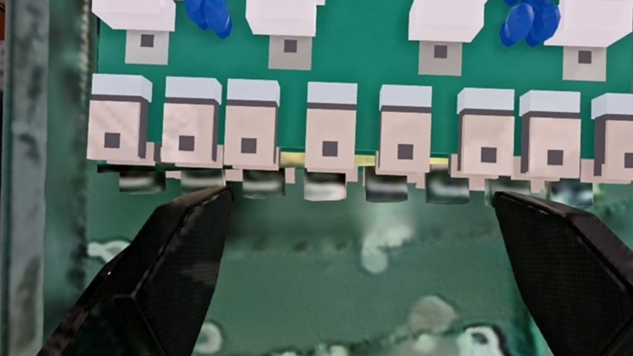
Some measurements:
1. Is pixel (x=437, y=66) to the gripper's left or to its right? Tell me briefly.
Looks like right.
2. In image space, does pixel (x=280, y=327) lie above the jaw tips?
No.
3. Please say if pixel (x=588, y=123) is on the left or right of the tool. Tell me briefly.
Right, I think.
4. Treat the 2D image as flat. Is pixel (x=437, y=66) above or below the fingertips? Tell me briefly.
In the 2D image, pixel (x=437, y=66) is above the fingertips.
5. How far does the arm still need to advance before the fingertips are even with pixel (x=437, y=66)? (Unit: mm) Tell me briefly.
That'd be 21 millimeters.
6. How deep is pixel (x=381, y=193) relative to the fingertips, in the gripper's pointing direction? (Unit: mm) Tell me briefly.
Still 8 millimeters.
